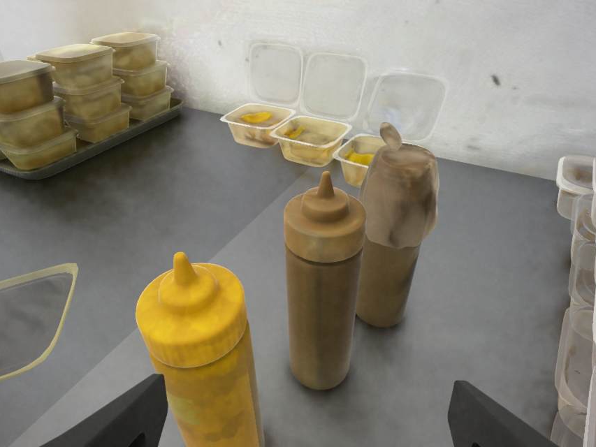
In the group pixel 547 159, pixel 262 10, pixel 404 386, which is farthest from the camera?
pixel 262 10

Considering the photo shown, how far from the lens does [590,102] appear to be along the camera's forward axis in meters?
0.567

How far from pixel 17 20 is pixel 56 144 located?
2.570 feet

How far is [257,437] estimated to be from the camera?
26.5 centimetres

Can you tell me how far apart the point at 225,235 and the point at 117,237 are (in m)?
0.152

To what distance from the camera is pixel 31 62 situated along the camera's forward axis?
635 millimetres

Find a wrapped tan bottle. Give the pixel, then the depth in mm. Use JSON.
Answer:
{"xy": [412, 202], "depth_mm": 297}

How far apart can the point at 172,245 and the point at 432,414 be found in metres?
0.367

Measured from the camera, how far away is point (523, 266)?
471mm

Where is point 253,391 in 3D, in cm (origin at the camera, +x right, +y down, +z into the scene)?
(-2.8, 10.7, 23.7)

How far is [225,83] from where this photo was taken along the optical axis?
2.839 feet

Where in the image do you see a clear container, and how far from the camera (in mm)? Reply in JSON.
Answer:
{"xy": [24, 331], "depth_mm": 320}

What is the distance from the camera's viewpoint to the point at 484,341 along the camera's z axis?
0.383 metres

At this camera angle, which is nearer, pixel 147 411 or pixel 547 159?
pixel 147 411

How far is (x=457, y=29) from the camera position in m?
0.597

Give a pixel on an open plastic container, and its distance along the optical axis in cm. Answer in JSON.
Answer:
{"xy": [333, 96], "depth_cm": 72.6}

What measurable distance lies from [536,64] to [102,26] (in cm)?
98.6

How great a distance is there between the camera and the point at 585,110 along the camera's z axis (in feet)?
1.885

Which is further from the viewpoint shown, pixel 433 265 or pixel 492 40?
pixel 492 40

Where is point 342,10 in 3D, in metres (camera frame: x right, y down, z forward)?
(0.077, -0.376, 0.662)
